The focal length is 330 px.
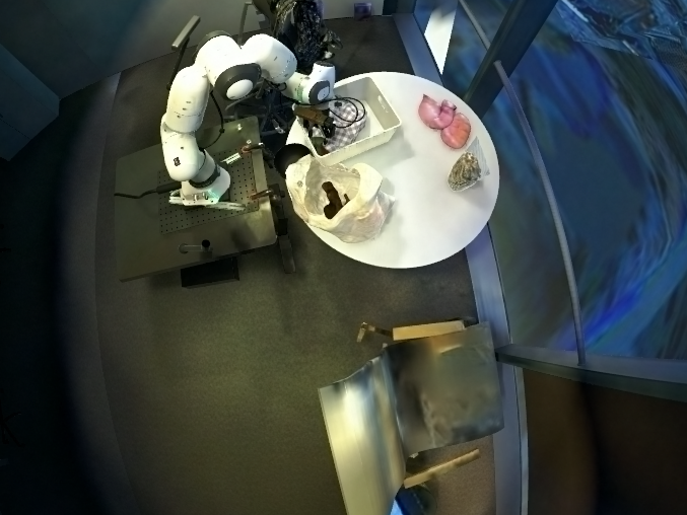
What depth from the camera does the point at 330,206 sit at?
1.248 metres

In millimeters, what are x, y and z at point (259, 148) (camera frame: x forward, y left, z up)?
(1286, 354, 454)

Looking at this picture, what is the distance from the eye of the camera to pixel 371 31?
2412mm

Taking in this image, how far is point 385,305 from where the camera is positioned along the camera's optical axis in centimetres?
201.4

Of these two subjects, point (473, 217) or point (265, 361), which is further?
point (265, 361)

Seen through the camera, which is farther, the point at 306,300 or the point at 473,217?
the point at 306,300

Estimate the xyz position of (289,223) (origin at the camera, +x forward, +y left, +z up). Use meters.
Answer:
(2.102, 0.350, 0.220)

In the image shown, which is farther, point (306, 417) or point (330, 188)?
point (306, 417)

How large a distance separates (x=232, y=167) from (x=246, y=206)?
190 mm

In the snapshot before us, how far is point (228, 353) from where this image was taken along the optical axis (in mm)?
1956

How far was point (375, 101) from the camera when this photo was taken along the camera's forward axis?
1341 millimetres

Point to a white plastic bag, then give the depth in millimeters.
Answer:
[368, 206], 1078 millimeters

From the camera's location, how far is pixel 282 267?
6.737 feet

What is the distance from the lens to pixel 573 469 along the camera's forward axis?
995 mm

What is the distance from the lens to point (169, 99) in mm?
691

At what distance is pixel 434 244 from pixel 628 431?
1086mm

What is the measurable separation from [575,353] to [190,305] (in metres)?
2.262

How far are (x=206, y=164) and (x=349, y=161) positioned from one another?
0.622 m
